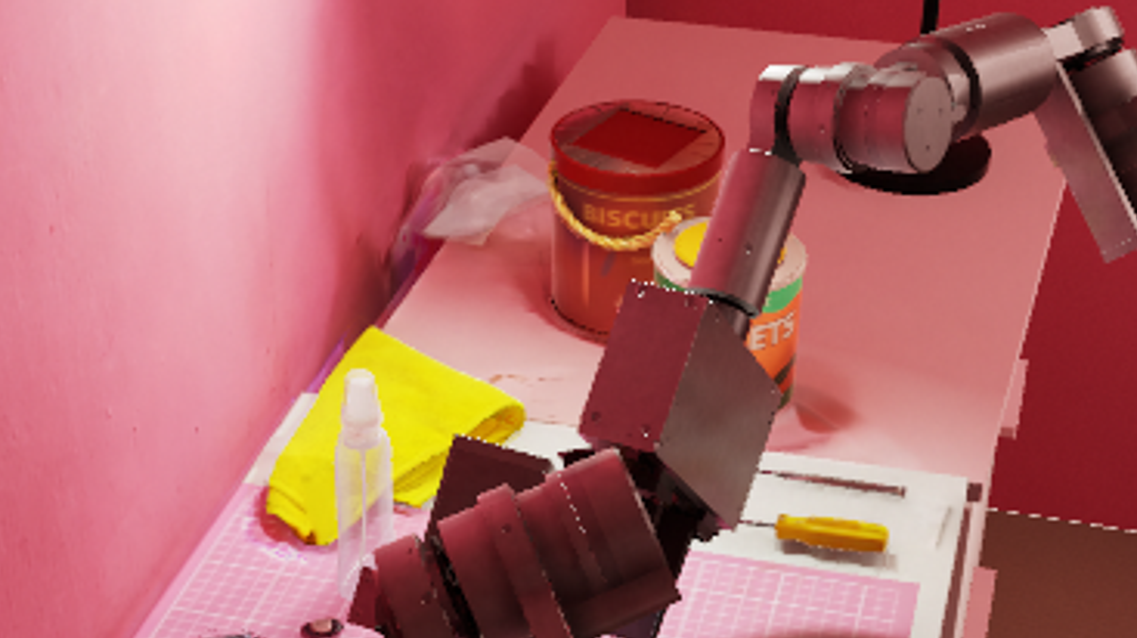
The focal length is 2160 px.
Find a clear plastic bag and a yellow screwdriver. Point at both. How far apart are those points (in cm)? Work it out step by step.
Clear plastic bag: pixel (484, 199), depth ≈ 171.8 cm
Yellow screwdriver: pixel (862, 537), depth ≈ 134.9 cm
Offset in the image plane ≈ 34.7 cm
Depth offset = 171.8 − 134.9 = 36.9 cm
Straight-line distance = √(offset in the image plane² + depth offset²) = √(34.7² + 36.9²) = 50.7 cm
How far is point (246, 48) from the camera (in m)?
1.37
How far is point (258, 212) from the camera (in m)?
1.43
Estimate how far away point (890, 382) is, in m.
1.54
